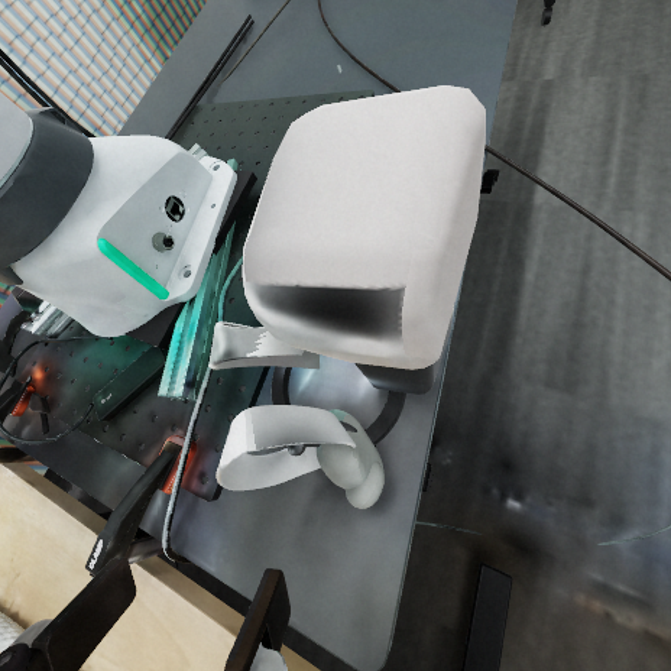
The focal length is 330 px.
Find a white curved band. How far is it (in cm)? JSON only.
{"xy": [320, 430], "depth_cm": 17.2}
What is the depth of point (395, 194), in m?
0.08
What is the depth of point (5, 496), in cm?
34.3
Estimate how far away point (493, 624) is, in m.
0.70
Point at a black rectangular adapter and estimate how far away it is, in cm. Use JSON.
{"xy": [113, 394], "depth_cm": 31.1}
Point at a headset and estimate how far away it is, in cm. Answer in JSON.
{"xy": [369, 172], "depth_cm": 7.9}
